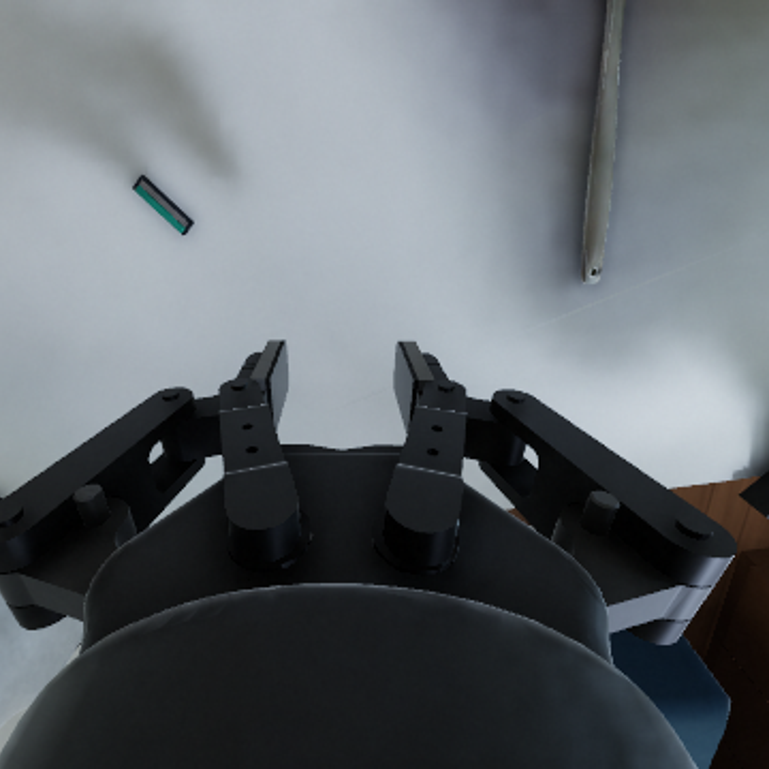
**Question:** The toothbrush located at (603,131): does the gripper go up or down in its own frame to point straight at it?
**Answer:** Up.

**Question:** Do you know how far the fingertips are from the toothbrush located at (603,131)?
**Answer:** Around 0.201 m.

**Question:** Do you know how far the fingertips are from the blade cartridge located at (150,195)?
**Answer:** Around 0.179 m.

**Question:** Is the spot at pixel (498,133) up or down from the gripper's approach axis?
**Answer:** Up.

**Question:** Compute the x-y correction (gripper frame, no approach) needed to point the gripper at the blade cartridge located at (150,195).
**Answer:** Left 0.118 m, then up 0.057 m.

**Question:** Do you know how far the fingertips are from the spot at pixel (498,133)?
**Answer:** Around 0.176 m.

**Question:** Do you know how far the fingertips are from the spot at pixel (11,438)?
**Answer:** Around 0.336 m.

